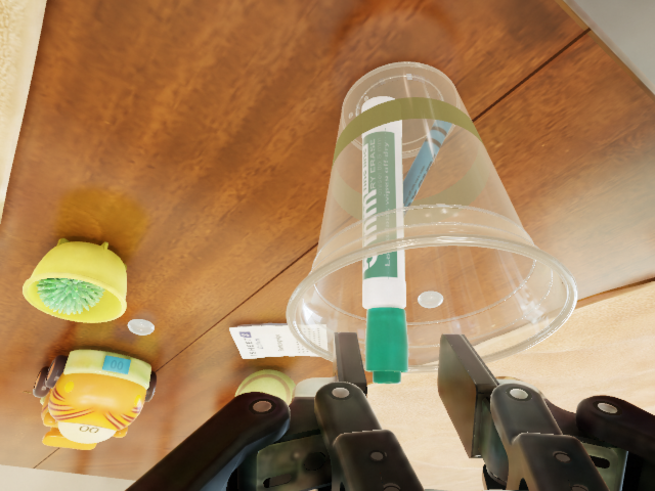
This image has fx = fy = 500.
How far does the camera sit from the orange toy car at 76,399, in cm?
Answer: Approximately 42.4 cm.
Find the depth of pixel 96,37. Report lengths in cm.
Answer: Approximately 20.5 cm.
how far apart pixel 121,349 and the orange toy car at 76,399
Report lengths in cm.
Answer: Approximately 5.4 cm.
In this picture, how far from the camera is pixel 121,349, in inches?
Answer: Approximately 17.9 in.
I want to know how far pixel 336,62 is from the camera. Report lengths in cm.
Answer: Approximately 21.5 cm.
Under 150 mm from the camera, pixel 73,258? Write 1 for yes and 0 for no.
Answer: 0
